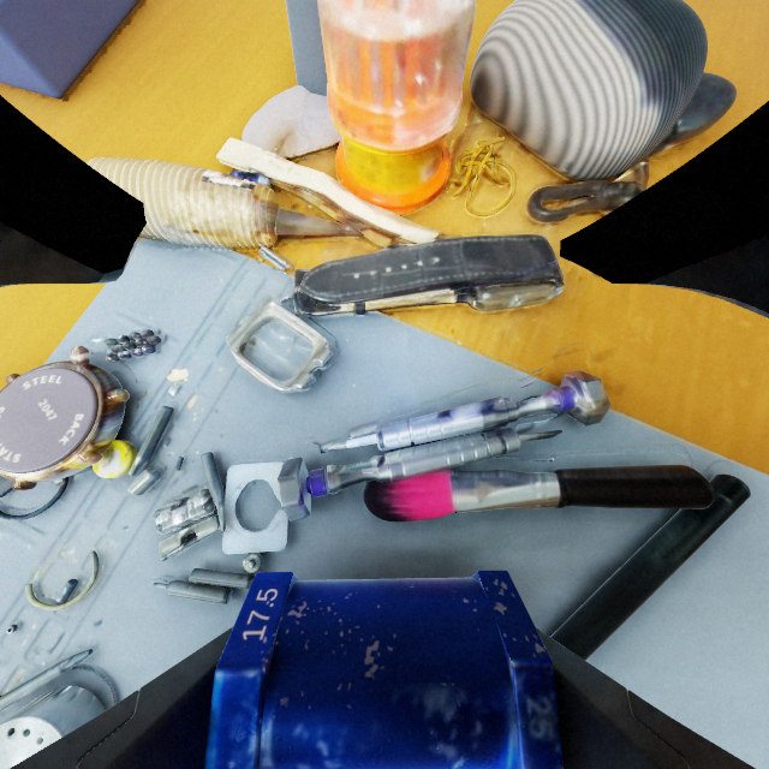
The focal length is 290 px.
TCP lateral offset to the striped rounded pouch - 8.9 cm right
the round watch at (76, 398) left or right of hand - left
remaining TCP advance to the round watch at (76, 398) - 1.2 cm
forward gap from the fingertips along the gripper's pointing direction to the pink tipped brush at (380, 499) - 1.5 cm
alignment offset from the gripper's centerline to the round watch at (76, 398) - 11.1 cm left, then 7.2 cm up
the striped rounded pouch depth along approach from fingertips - 1.6 cm
